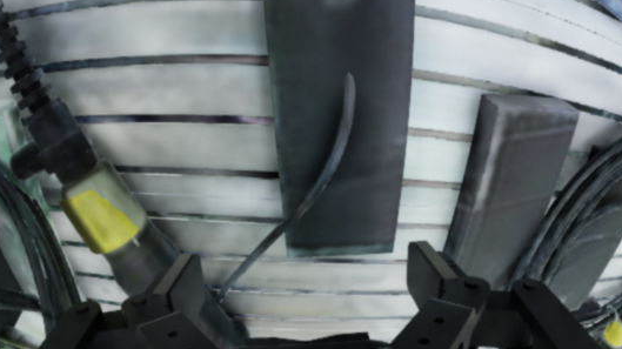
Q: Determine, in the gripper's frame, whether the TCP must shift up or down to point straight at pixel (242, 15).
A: Up.
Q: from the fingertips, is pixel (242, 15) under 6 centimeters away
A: Nope.
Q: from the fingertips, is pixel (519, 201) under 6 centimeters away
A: Nope.
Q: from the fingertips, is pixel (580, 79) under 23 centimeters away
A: Yep.
